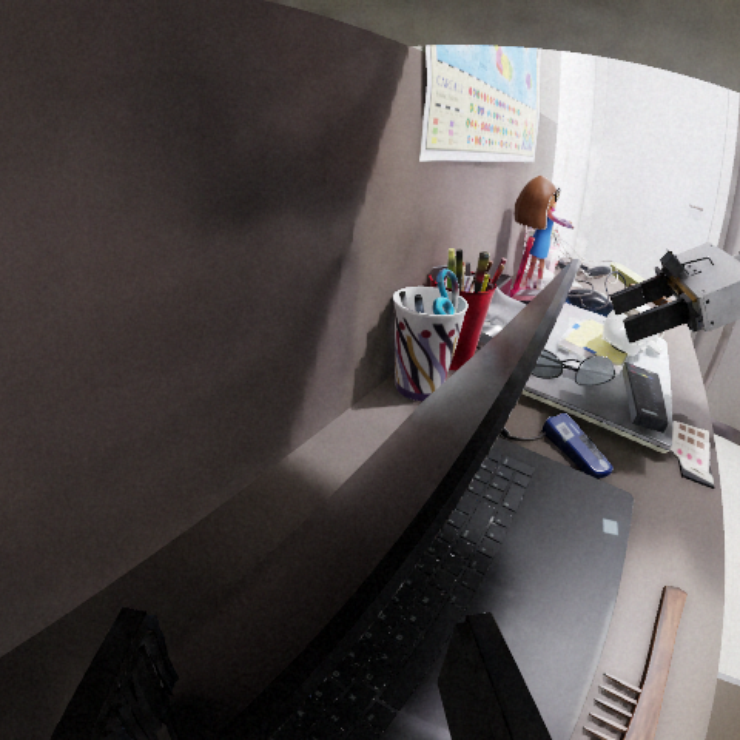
- Should the jaws be shifted right to match up with the wooden comb at (657,680)? Answer yes or no.
- Yes
- Should the jaws be shifted right to match up with point (463,566)? Answer yes or no.
- Yes
- Should the jaws be shifted right to match up with point (528,43)? Answer yes or no.
- Yes
